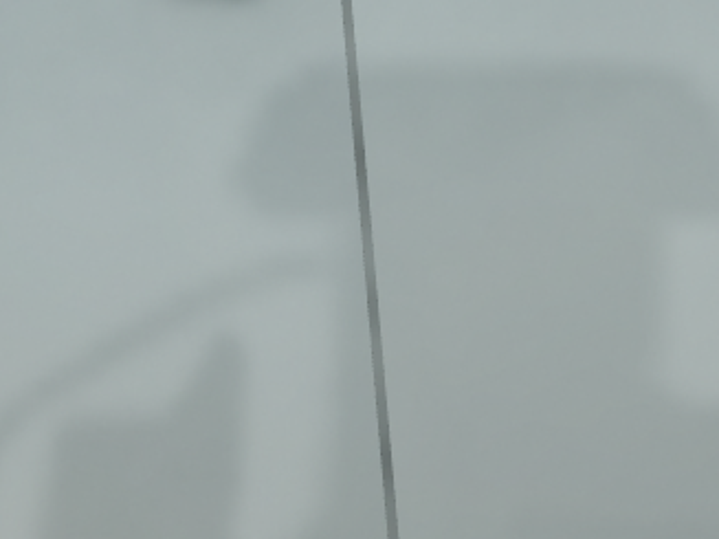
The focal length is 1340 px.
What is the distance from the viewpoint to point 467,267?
0.242 metres

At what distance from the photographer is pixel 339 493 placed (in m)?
0.234

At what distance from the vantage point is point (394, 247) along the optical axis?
241 mm

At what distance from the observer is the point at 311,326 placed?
0.778ft

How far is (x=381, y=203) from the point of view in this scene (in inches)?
9.51

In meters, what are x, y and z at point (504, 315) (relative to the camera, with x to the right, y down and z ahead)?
(0.026, 0.008, 0.241)

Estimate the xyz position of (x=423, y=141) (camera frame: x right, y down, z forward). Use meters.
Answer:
(0.012, -0.023, 0.244)

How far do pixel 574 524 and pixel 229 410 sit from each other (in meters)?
0.064

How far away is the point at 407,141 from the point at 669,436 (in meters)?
0.070

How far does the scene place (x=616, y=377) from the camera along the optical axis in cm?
24.2

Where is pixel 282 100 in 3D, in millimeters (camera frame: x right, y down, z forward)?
(-14, -31, 242)

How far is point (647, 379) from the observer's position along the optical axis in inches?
9.57

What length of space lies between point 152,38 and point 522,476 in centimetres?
10.3

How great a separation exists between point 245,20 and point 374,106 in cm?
2.9

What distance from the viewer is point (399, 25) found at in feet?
0.808

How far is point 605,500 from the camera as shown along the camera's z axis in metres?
0.239

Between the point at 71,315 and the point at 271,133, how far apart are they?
0.159 feet

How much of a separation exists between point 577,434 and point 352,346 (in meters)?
0.043
